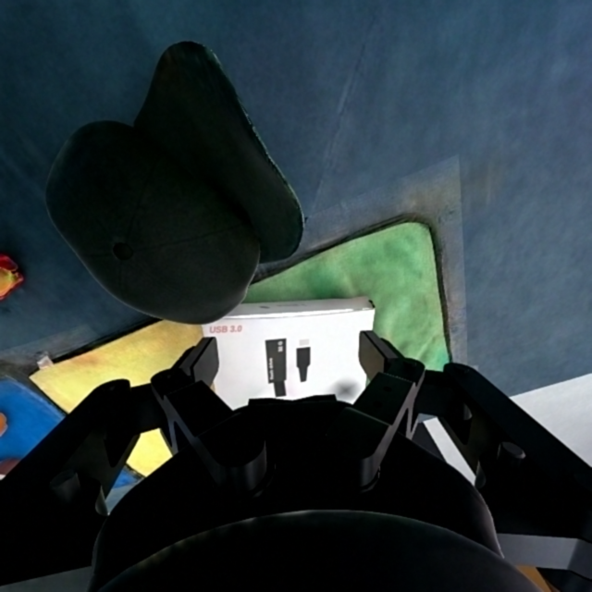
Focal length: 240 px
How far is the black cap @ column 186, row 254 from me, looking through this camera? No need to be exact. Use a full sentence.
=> The camera is separated from the black cap @ column 186, row 254 by 0.19m.
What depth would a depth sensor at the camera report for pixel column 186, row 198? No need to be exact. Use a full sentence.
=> The range from the camera to pixel column 186, row 198 is 0.18m.
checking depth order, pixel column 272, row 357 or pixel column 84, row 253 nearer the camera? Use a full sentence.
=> Checking pixel column 272, row 357 against pixel column 84, row 253, the one with less depth is pixel column 84, row 253.
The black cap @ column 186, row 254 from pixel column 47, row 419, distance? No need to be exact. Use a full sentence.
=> The distance of the black cap @ column 186, row 254 from pixel column 47, row 419 is about 0.42m.
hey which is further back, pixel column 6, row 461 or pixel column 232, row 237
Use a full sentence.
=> Of pixel column 6, row 461 and pixel column 232, row 237, the more distant from the viewpoint is pixel column 6, row 461.
